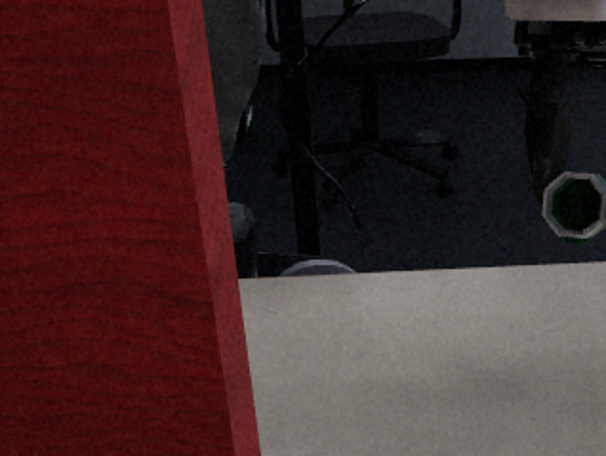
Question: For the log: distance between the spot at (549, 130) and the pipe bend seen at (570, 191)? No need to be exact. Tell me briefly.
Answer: Around 3 cm, point to point.

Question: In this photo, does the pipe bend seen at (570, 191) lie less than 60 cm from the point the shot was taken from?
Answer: Yes.

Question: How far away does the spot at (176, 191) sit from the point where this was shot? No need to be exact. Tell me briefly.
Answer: Roughly 19 cm.

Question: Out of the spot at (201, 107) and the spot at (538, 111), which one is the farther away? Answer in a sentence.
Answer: The farther one is the spot at (538, 111).

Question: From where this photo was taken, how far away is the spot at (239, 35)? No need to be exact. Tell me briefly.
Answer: Looks like 61 cm.

